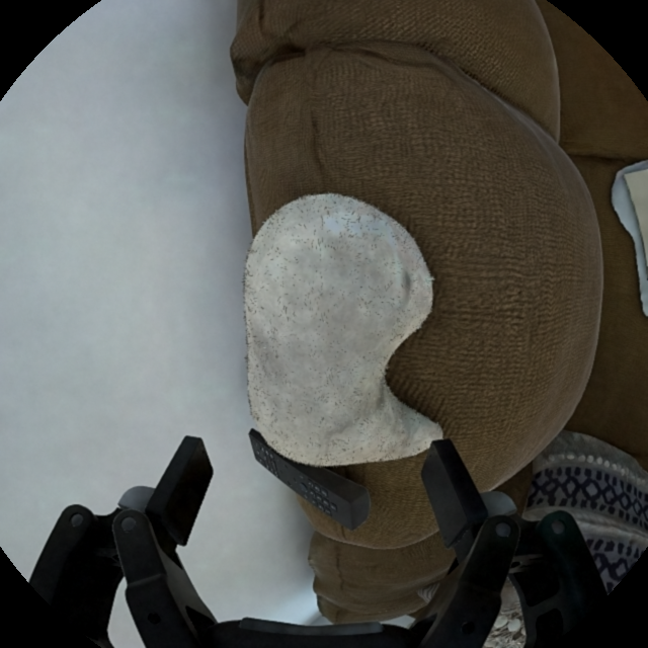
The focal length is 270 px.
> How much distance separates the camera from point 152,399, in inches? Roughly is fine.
approx. 11 in
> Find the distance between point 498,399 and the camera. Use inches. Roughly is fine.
approx. 6 in
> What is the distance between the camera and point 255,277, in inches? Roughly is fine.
approx. 4 in
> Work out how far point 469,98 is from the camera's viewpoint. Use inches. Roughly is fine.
approx. 5 in
